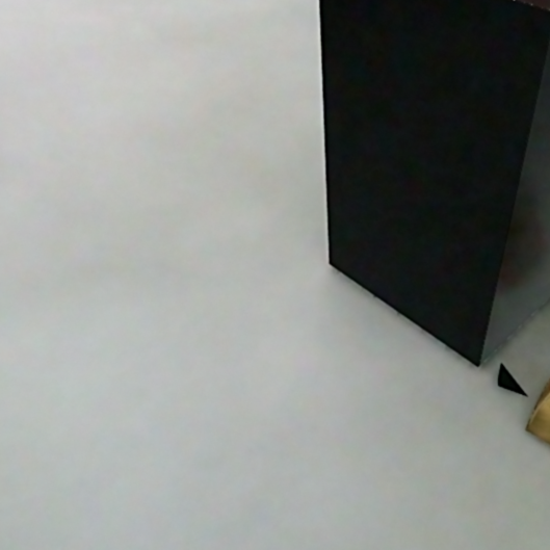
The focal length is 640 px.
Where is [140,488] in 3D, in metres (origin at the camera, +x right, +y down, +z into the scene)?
(-0.259, 0.413, 1.289)

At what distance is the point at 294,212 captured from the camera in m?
1.84

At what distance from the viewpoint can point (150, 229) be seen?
1.84 m

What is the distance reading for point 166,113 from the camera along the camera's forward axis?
7.495ft

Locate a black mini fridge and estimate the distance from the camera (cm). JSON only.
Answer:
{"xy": [450, 194], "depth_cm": 117.3}

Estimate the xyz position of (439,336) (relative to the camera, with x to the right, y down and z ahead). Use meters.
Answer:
(0.375, 0.139, 1.446)

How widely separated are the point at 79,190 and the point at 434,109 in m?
1.26

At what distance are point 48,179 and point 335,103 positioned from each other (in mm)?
1134

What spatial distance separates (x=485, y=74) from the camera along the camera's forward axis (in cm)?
96.9

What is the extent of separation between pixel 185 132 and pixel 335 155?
939mm

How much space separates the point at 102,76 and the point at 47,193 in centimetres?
75.0

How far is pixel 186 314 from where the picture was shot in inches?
62.89

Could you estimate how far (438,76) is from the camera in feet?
3.43

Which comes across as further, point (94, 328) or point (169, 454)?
point (94, 328)

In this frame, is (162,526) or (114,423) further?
(114,423)

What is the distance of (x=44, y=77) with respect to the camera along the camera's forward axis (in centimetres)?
255.3

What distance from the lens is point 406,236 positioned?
52.98 inches

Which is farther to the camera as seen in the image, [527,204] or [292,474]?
[292,474]
